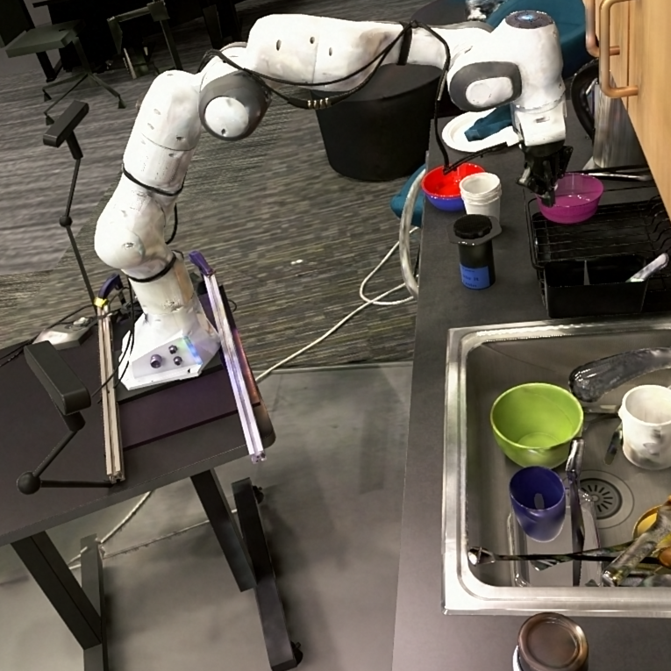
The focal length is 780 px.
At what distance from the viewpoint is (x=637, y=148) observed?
1.63 metres

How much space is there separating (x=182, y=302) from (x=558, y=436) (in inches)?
29.03

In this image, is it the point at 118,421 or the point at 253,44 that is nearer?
the point at 253,44

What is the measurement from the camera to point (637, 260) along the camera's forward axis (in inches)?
49.46

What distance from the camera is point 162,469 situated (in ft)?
4.68

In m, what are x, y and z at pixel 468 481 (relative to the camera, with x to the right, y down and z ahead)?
(0.197, 0.217, 1.179)

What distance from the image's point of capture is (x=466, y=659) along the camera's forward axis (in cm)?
96.2

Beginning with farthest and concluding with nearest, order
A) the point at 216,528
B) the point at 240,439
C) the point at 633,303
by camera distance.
the point at 216,528
the point at 240,439
the point at 633,303

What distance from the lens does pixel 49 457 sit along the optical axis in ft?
3.62

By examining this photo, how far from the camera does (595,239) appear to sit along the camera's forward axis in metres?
1.46

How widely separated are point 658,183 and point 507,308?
709 millimetres

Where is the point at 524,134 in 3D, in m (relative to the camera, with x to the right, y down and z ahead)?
(0.297, -0.317, 1.234)

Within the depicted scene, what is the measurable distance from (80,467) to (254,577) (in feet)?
2.33

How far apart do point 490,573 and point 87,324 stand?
1087 millimetres

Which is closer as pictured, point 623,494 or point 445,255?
point 623,494

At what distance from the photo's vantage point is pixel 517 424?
1.37 metres

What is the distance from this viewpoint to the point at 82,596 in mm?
1955
